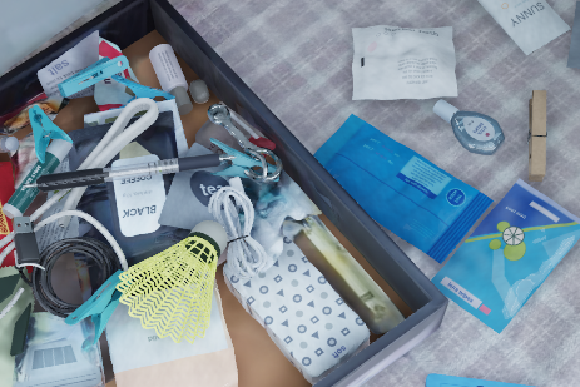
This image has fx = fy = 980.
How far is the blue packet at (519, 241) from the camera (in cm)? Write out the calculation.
Physical size ~ 10.6 cm
Edge pixels: (463, 309), (554, 201)
Size in pixels = sqrt((554 - 463)**2 + (309 - 201)**2) = 141 px
Distance from the camera = focal length * physical size / size in pixels = 980 * 10.6 / 141 = 73.7 cm
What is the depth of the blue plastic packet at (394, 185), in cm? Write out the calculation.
Physical size ~ 12.8 cm
Edge pixels: (326, 141), (467, 232)
Size in pixels = sqrt((467 - 326)**2 + (232 - 141)**2) = 168 px
Distance from the camera = focal length * physical size / size in pixels = 980 * 12.8 / 168 = 74.7 cm
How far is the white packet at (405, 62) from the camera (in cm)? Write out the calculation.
Physical size ~ 7.8 cm
Edge pixels: (353, 62), (455, 62)
Size in pixels = 455 - 353 = 102 px
Distance from the camera = focal length * physical size / size in pixels = 980 * 7.8 / 102 = 74.9 cm
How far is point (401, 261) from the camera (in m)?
0.665
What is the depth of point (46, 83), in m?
0.778
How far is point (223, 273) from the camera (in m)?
0.711
